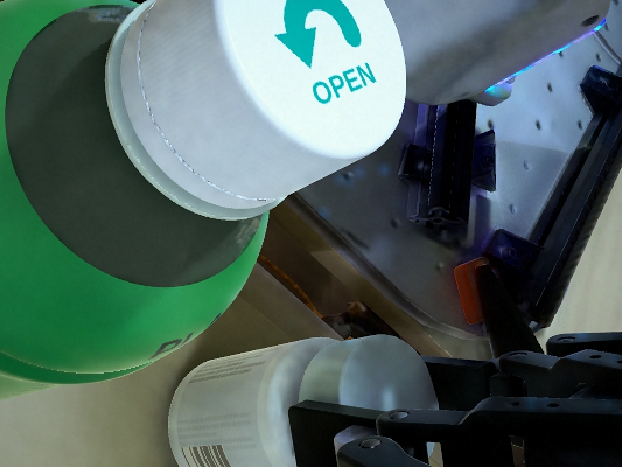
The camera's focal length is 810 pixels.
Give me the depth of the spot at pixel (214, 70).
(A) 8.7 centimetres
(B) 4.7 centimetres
A
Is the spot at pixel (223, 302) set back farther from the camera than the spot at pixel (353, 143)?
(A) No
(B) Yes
B
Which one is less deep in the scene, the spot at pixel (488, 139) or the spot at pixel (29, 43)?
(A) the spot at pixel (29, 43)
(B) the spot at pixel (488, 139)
A
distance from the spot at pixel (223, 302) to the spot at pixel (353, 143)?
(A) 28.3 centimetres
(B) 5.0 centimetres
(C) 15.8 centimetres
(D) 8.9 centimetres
B
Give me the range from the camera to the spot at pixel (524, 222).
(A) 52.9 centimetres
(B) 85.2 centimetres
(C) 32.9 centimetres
A
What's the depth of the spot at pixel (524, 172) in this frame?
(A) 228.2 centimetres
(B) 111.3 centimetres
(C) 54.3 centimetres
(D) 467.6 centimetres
C
